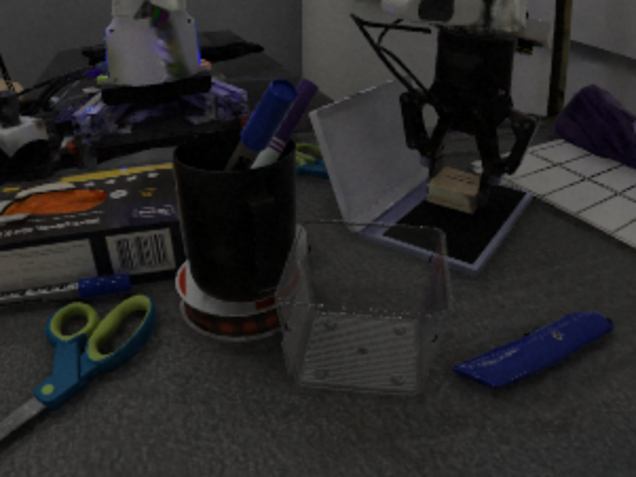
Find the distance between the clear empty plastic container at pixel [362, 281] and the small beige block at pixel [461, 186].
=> 18.8cm.
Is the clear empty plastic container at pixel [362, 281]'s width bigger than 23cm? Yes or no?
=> No.
